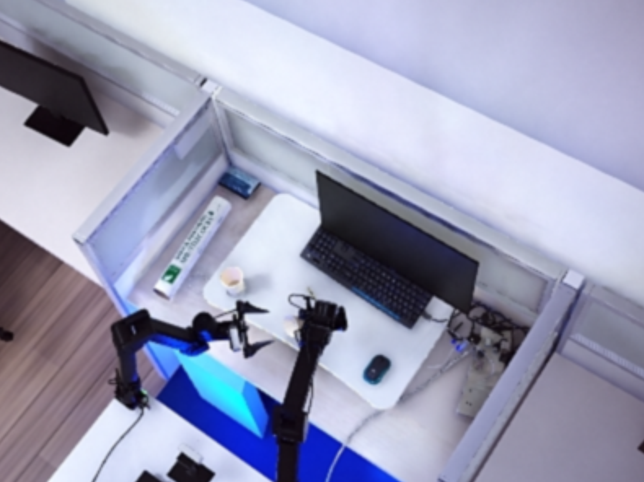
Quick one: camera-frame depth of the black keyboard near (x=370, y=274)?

2.89 metres.

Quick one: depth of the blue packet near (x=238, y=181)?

3.15 metres.

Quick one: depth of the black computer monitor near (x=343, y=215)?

2.77 metres.

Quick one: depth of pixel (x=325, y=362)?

2.81 metres.

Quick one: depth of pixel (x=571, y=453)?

2.69 metres.

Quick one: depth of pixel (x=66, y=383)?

3.69 metres.

